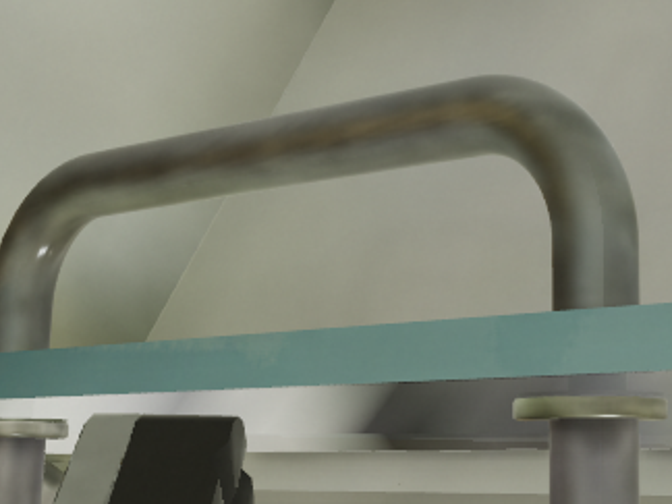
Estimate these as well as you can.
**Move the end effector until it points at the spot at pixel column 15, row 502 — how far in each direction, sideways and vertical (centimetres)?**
left 14.3 cm, then down 19.6 cm

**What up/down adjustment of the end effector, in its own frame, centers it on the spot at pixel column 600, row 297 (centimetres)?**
down 7.9 cm

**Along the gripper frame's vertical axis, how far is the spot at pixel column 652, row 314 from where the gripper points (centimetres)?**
down 2.6 cm

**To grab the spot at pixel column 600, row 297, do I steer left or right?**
right

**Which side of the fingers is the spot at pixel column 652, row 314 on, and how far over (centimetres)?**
right 1.8 cm

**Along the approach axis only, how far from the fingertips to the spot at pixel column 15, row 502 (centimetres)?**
18.5 cm

